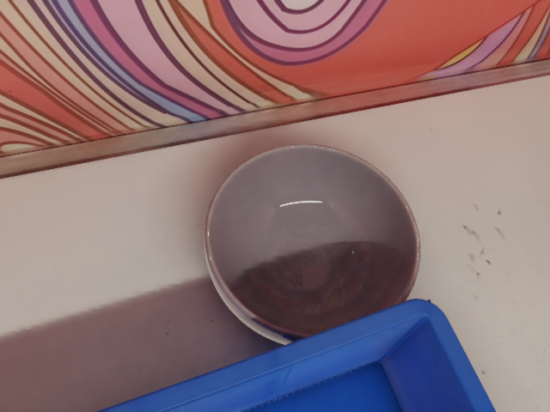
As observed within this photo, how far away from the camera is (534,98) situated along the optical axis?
0.538m

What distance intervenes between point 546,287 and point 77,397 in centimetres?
38.0

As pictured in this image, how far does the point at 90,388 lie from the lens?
0.352 m

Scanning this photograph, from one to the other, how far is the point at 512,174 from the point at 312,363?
0.305 meters

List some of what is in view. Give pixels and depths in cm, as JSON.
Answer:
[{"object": "greyish purple bowl", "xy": [291, 225], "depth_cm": 42.2}]

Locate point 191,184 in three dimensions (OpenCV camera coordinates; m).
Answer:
(-0.073, -0.018, 0.442)

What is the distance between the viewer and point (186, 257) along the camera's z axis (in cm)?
40.8

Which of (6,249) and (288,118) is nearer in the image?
(6,249)

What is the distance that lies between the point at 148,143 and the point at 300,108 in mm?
156

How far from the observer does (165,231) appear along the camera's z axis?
417 mm

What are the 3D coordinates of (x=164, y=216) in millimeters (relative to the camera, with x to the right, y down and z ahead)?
(-92, 9, 424)

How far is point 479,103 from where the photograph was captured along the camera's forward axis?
0.526 meters

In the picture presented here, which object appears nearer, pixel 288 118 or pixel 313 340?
pixel 313 340

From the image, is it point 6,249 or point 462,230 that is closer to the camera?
point 6,249

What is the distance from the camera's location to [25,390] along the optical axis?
34.7 cm

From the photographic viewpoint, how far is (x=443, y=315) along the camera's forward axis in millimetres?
301

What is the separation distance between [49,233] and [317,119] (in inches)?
10.28

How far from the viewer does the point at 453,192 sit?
0.467m
